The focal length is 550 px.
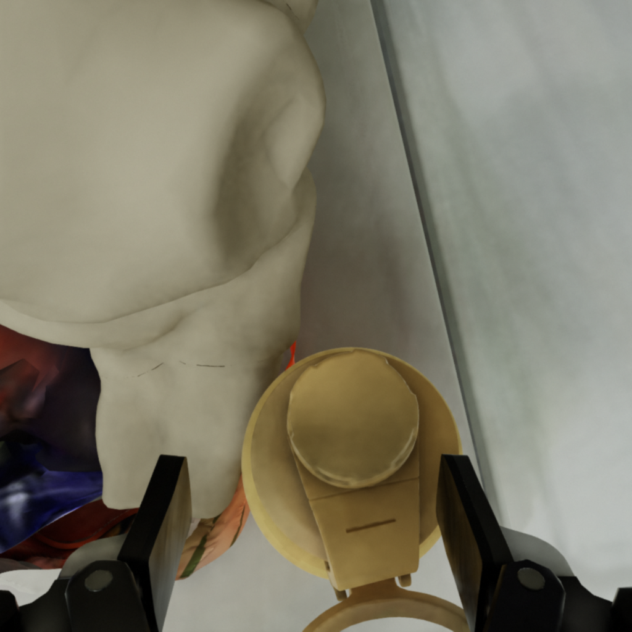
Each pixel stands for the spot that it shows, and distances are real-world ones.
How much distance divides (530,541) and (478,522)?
0.012 meters

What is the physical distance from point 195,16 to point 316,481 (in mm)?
130

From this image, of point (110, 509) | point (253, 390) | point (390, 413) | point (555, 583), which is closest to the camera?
point (555, 583)

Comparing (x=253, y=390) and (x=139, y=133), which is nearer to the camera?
(x=139, y=133)

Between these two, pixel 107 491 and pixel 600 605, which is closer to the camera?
pixel 600 605

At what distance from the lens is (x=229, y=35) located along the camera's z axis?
0.119 meters

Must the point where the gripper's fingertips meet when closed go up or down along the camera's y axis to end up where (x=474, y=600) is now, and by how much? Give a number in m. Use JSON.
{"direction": "down", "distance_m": 0.018}

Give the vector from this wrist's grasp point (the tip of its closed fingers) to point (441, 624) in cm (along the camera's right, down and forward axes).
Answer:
(3.6, 4.8, 0.6)

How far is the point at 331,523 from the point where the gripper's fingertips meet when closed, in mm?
25

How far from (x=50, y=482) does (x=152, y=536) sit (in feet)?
0.695

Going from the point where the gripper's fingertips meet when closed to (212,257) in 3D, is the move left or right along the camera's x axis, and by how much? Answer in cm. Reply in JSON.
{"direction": "left", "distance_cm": 2.6}

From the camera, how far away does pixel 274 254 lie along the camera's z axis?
0.214 metres

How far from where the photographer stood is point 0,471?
0.900 feet

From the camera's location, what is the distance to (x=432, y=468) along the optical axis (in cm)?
17.9

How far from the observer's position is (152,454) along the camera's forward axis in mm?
267

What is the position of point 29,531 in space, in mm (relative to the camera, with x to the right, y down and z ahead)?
(-158, 119, 305)

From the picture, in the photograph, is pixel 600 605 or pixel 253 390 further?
pixel 253 390

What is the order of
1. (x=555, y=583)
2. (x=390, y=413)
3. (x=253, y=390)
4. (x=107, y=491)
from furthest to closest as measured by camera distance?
(x=107, y=491) > (x=253, y=390) > (x=390, y=413) > (x=555, y=583)

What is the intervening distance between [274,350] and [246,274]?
0.040 meters

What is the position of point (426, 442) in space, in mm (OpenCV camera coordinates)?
(36, 41, 181)

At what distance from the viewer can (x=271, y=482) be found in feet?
0.587

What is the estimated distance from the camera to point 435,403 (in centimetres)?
18.5

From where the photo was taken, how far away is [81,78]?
11.5 cm

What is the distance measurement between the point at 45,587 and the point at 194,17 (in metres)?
0.320

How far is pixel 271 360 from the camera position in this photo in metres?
0.243

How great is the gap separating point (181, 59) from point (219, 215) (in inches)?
1.36

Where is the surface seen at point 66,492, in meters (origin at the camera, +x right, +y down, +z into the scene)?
(-0.136, 0.097, 0.301)
